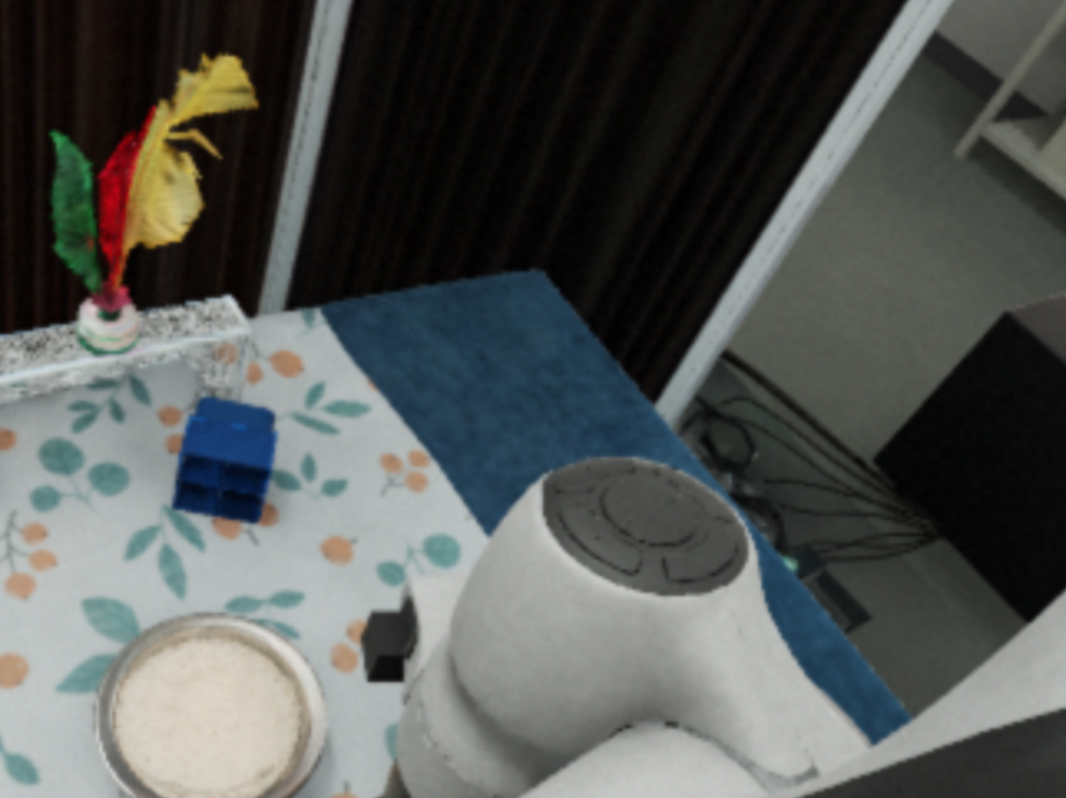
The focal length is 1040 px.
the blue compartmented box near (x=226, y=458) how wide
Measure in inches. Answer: Best guess: 2.5 inches.
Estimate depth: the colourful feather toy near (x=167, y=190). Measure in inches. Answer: 23.2 inches or so.
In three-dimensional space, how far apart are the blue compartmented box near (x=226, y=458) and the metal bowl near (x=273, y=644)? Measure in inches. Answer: Somewhere around 5.3 inches.
